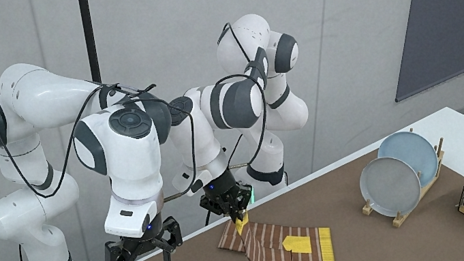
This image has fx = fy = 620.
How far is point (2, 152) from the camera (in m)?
1.46
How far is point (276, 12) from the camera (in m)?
2.45
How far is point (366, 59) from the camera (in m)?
2.91
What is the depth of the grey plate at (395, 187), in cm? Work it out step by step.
Actual size ≈ 18.0 cm
Opposite edges: (359, 186), (421, 186)
Size in pixels = 421 - 359 = 62 px
Depth = focal length * actual size / size in pixels = 620 * 18.0 / 62 = 180.0 cm
